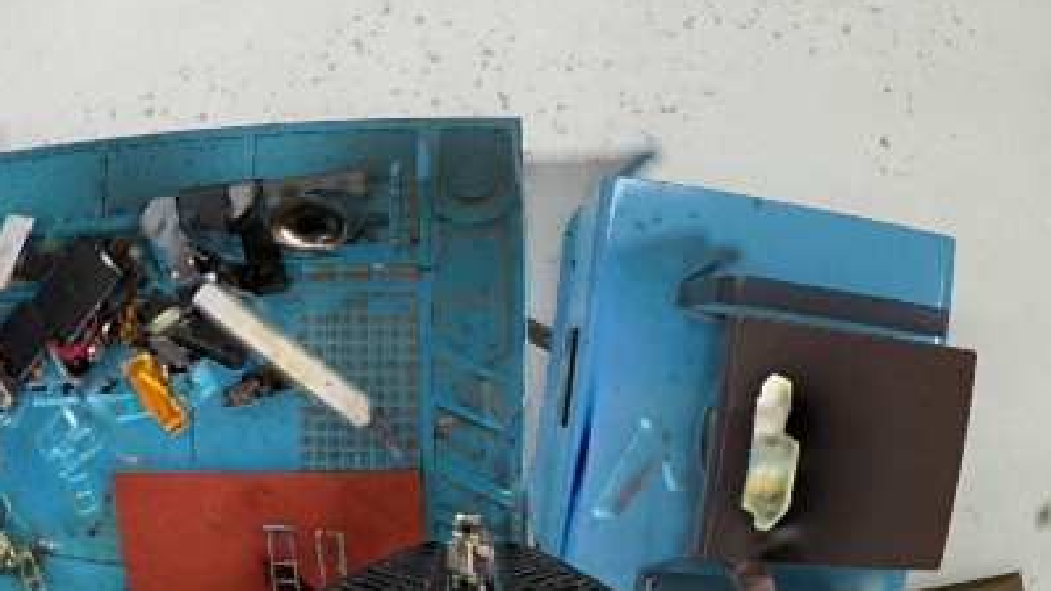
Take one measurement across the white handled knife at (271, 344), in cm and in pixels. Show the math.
Actual span ~ 12.9 cm
Opposite edges: (199, 290), (399, 441)
Apparent span = sqrt((399 - 199)**2 + (441 - 290)**2) = 251 px
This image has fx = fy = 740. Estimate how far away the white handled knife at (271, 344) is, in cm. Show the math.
Depth = focal length * actual span / apparent span = 740 * 12.9 / 251 = 38.0 cm
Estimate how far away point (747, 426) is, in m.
0.21
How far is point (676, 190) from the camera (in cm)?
27.2
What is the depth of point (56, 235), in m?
0.37
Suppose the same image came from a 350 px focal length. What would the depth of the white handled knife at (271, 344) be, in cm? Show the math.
Depth = focal length * actual span / apparent span = 350 * 12.9 / 251 = 18.0 cm
